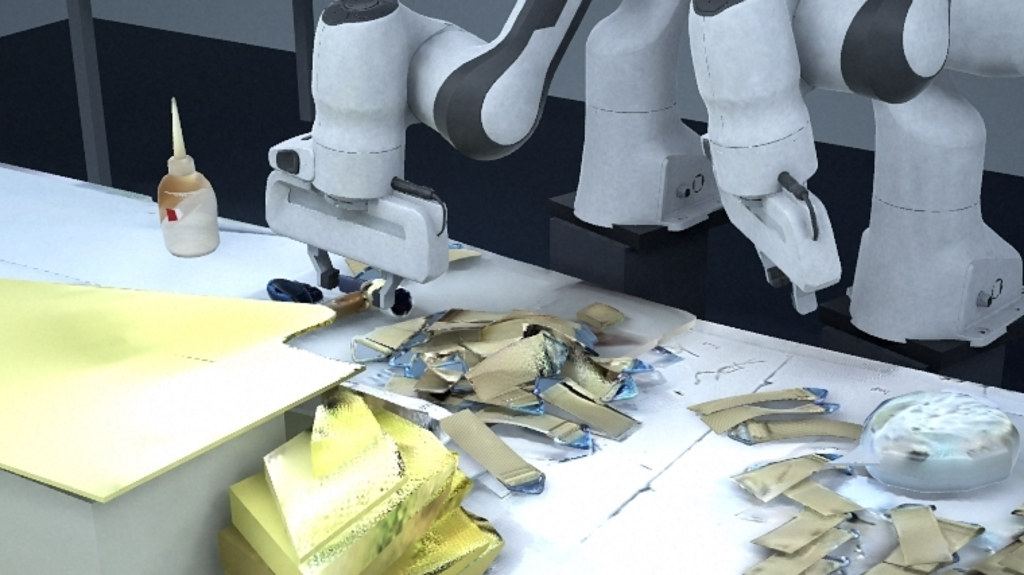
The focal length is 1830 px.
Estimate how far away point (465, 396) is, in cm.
175.3
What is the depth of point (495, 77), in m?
1.65
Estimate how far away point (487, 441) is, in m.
1.67
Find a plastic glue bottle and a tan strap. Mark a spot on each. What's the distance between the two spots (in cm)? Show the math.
Plastic glue bottle: pixel (190, 204), depth ≈ 208.7 cm
Tan strap: pixel (774, 568), depth ≈ 149.1 cm
Difference in the image plane ≈ 71.8 cm
Depth difference = 208.7 − 149.1 = 59.6 cm
Distance = √(difference in the image plane² + depth difference²) = √(71.8² + 59.6²) = 93.3 cm
